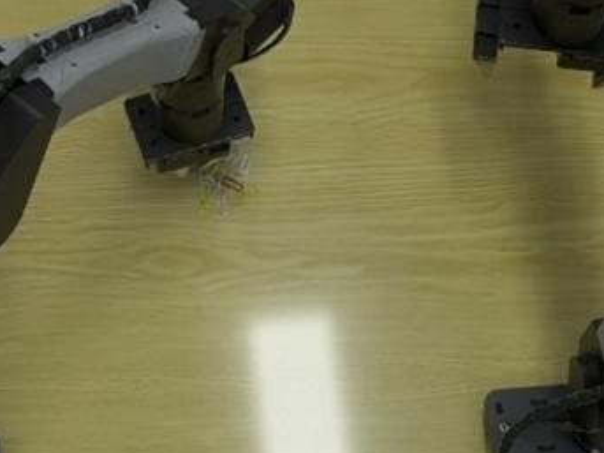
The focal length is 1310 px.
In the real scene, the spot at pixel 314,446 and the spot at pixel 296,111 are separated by 32.7 centimeters, point to point.
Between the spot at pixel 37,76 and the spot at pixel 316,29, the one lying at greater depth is the spot at pixel 316,29.
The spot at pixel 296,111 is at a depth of 126.6 centimeters.
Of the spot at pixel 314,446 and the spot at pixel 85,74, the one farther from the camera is the spot at pixel 314,446.
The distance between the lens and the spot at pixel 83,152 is 123.8 centimeters.
